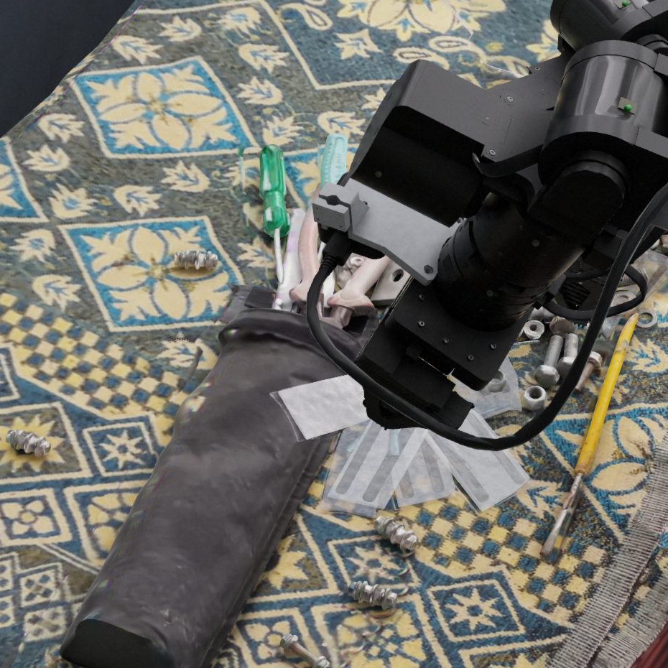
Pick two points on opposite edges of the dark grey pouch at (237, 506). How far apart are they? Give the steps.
Physical size ≈ 10.6 cm
Endpoints: (153, 468), (286, 529)
Size in the image = √((286 - 153)² + (529 - 468)²) = 146 px
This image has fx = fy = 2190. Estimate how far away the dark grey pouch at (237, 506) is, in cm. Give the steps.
Distance = focal length × physical size / size in the image = 2190 × 10.6 / 146 = 159.0 cm
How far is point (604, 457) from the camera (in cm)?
158.6
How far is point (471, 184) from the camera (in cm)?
110.0
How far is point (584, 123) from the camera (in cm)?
103.9
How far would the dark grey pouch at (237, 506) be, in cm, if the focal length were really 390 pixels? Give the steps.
Distance = focal length × physical size / size in the image = 390 × 10.6 / 146 = 28.3 cm
